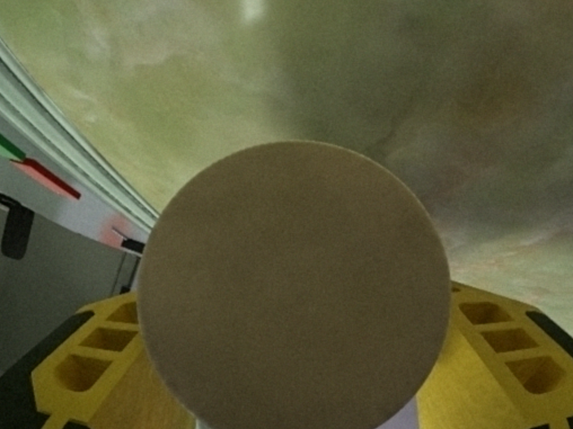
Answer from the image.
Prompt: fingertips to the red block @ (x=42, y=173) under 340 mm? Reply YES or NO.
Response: YES

